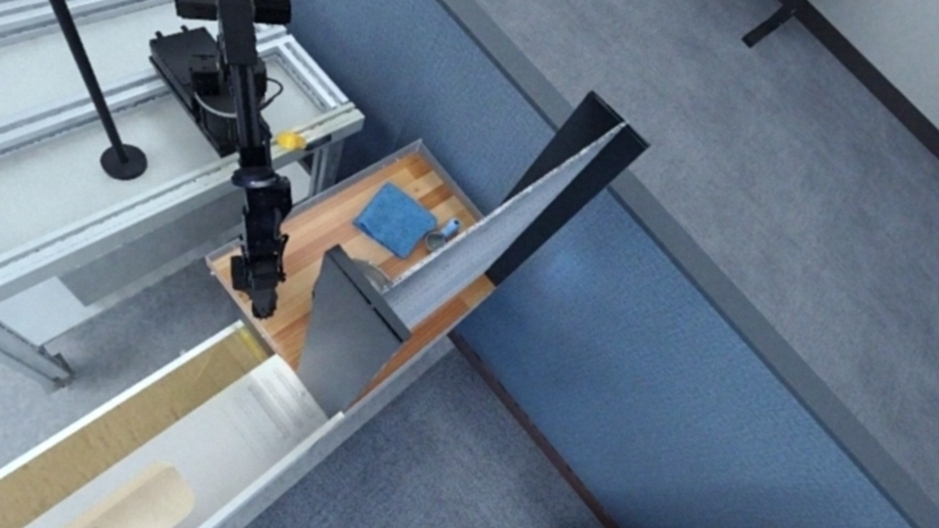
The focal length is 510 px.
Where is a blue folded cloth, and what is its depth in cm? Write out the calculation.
Pixel: (404, 221)
Edges: (370, 202), (420, 239)
Size in the image = sqrt((420 - 370)^2 + (239 - 202)^2) = 62 px
Physical size: about 10.5 cm
Depth = focal length * physical size / size in the image = 510 * 10.5 / 62 = 86.4 cm
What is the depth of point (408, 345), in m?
0.784
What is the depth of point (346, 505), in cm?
115.6
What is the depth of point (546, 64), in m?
2.066
